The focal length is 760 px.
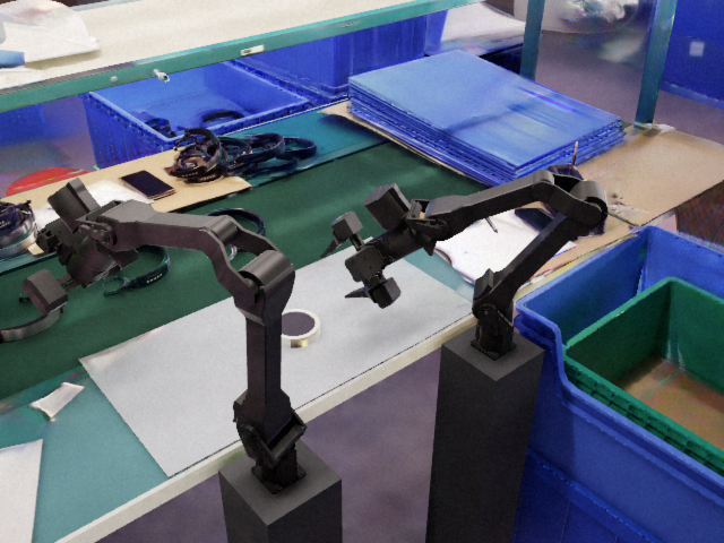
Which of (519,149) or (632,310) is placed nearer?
(632,310)

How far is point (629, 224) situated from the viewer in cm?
185.1

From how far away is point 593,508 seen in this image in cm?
161.3

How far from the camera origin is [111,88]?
110.20 inches

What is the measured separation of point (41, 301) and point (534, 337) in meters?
0.940

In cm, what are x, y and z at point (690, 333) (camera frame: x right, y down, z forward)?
(79.4, 14.9, 184.0)

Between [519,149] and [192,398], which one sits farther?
[519,149]

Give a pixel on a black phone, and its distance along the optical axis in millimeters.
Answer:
(148,183), 1995 millimeters

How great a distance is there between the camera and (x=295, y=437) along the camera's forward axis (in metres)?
1.153

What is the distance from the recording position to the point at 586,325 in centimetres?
184.0

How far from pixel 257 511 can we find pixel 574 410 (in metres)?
0.725

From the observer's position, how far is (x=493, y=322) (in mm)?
1382

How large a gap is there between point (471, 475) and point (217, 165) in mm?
1043

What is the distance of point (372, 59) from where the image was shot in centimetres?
265.9

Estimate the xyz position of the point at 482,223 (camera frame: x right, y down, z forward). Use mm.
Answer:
(292, -117, 1847)

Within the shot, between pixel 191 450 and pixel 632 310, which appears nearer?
pixel 191 450

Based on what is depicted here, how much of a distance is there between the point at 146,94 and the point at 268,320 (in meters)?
2.147

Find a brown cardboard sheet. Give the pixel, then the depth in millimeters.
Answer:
(591,241), 1783 millimeters

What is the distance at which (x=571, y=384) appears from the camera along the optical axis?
5.084ft
